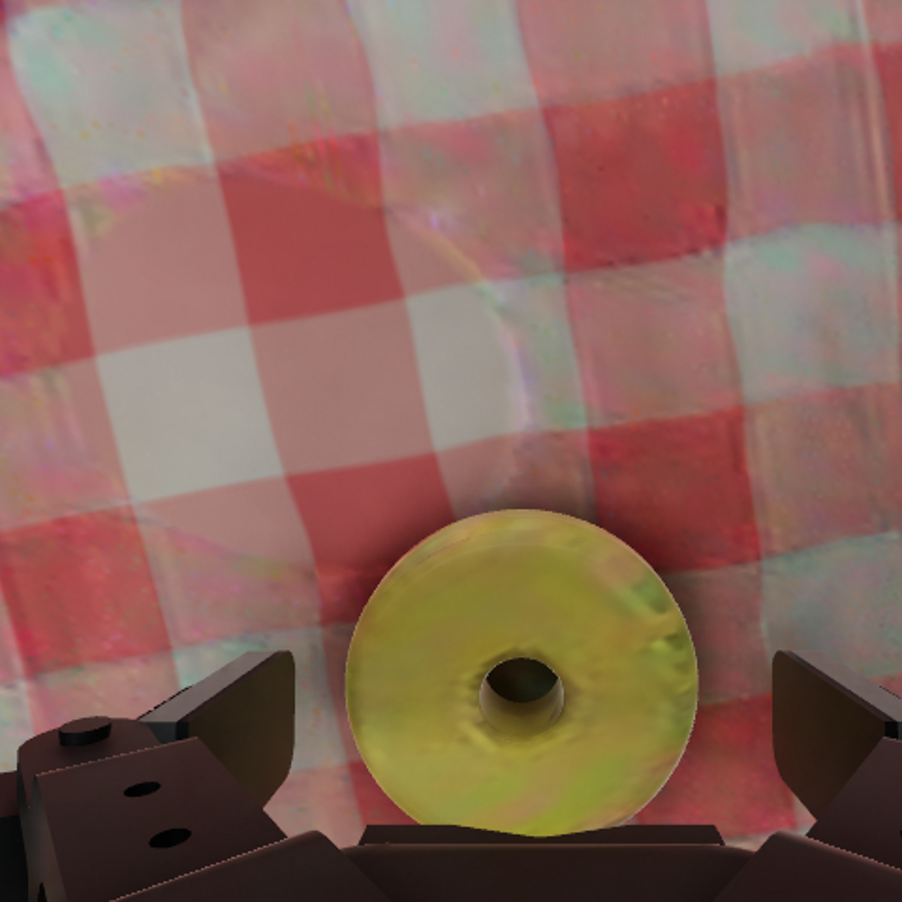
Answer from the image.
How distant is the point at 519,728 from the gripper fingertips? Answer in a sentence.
The point at 519,728 lies roughly 1.0 centimeters from the fingertips.
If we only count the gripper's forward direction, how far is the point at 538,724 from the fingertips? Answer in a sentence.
The axial distance from the jaws to the point at 538,724 is 0.5 centimeters.
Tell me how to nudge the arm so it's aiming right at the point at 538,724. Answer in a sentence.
To center the point at 538,724 on the tool axis, the gripper moves 0.1 centimeters right and 0.7 centimeters down.
